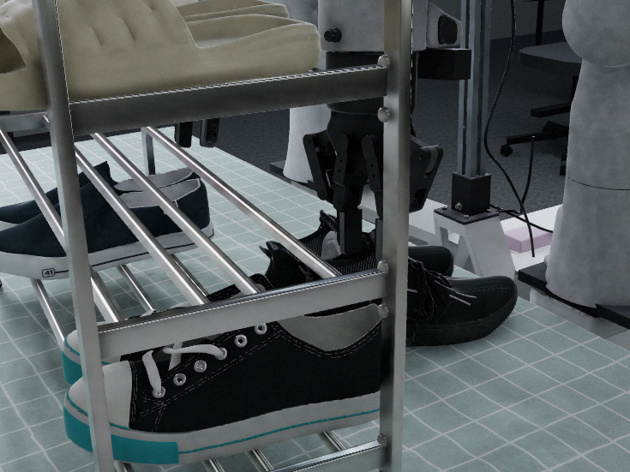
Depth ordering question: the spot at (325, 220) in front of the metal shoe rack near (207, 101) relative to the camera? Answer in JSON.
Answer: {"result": false}
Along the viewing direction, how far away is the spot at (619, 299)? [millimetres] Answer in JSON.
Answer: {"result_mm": 1065}
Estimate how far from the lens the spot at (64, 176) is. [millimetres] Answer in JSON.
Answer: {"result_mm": 516}
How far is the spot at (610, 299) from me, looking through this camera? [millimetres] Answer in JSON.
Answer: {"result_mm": 1067}
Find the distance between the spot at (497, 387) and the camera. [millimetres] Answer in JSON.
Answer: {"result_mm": 936}
